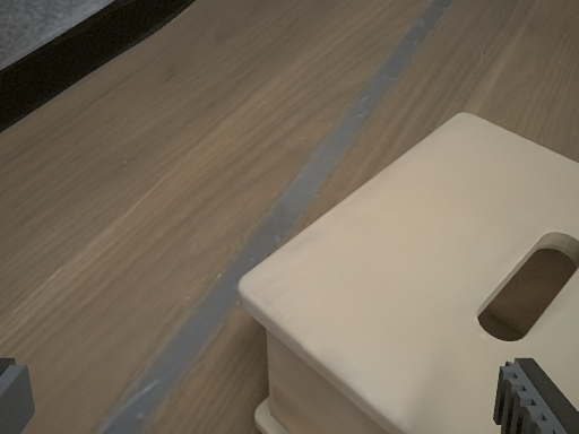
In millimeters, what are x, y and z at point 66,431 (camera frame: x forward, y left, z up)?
(267, 109, -104)

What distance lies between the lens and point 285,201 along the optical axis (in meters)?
0.381

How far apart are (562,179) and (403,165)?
0.217 ft

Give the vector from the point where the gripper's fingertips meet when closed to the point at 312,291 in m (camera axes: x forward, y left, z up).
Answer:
(0.079, -0.013, 0.009)

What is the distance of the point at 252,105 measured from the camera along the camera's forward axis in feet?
1.520

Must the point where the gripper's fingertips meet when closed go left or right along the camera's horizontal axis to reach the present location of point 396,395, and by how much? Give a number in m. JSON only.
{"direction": "right", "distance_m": 0.036}

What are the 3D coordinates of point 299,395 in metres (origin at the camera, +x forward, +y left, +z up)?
(0.221, -0.004, -0.072)

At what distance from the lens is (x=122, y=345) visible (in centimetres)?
30.1

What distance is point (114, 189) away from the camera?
0.389 m

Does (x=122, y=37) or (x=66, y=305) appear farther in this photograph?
(x=122, y=37)

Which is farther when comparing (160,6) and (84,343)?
(160,6)

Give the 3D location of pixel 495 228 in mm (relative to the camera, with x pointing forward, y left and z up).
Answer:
(209, -79, -5)

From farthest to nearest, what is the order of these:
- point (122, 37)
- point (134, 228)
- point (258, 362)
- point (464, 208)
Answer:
point (122, 37) > point (134, 228) > point (258, 362) > point (464, 208)

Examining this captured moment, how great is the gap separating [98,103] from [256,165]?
15.9 cm

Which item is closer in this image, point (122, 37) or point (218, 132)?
point (218, 132)

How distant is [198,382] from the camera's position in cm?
28.5

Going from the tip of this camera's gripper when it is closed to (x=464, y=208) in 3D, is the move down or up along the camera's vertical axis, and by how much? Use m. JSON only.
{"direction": "up", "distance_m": 0.037}

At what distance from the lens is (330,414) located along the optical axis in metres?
0.208

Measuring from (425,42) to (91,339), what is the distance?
41.7 centimetres

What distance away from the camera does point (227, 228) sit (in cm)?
36.3

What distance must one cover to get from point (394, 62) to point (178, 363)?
35.0 centimetres

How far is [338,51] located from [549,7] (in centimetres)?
25.4

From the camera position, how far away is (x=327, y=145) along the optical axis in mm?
425

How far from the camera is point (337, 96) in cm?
47.3

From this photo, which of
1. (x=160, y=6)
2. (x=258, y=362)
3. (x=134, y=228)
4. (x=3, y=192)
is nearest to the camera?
(x=258, y=362)

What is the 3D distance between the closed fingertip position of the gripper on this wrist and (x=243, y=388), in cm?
18.3

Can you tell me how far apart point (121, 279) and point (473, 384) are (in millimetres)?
230
